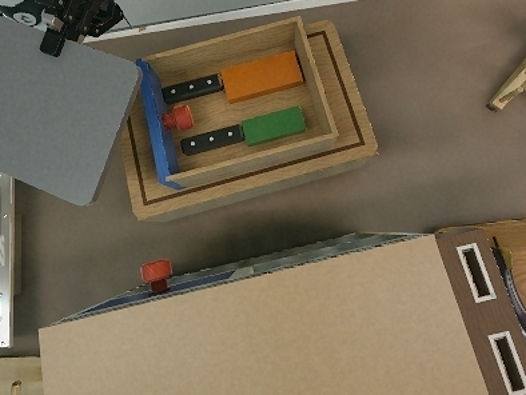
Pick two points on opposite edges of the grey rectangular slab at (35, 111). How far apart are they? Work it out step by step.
Real size ≈ 14.1 cm
Edge pixels: (12, 176), (56, 57)
Apparent size = √((56 − 12)² + (176 − 57)²) = 127 px
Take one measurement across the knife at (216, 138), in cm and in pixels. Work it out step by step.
Real size ≈ 8.3 cm
Edge pixels: (181, 148), (243, 132)
Apparent size = √((243 − 181)² + (148 − 132)²) = 64 px
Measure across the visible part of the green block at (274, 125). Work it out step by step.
Real size ≈ 7.8 cm
Edge pixels: (244, 134), (302, 118)
Apparent size = √((302 − 244)² + (134 − 118)²) = 60 px
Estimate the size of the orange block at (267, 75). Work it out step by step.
Real size ≈ 10.3 cm
Edge pixels: (224, 87), (298, 67)
Apparent size = √((298 − 224)² + (87 − 67)²) = 77 px
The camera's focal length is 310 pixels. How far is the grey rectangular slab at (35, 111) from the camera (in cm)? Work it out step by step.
Depth = focal length × real size / apparent size = 310 × 14.1 / 127 = 34.4 cm
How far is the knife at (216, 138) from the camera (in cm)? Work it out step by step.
Depth = focal length × real size / apparent size = 310 × 8.3 / 64 = 40.2 cm
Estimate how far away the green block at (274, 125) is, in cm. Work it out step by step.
Depth = focal length × real size / apparent size = 310 × 7.8 / 60 = 40.3 cm
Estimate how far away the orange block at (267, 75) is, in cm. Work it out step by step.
Depth = focal length × real size / apparent size = 310 × 10.3 / 77 = 41.5 cm
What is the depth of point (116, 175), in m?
0.566
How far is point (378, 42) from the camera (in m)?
0.584
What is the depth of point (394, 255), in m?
0.283
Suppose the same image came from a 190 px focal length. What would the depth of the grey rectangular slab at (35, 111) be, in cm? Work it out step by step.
Depth = focal length × real size / apparent size = 190 × 14.1 / 127 = 21.1 cm
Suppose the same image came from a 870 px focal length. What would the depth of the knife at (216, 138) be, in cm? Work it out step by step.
Depth = focal length × real size / apparent size = 870 × 8.3 / 64 = 112.8 cm
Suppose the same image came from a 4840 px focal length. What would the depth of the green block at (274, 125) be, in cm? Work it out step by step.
Depth = focal length × real size / apparent size = 4840 × 7.8 / 60 = 629.2 cm
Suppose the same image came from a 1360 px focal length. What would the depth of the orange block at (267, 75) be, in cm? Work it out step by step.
Depth = focal length × real size / apparent size = 1360 × 10.3 / 77 = 181.9 cm
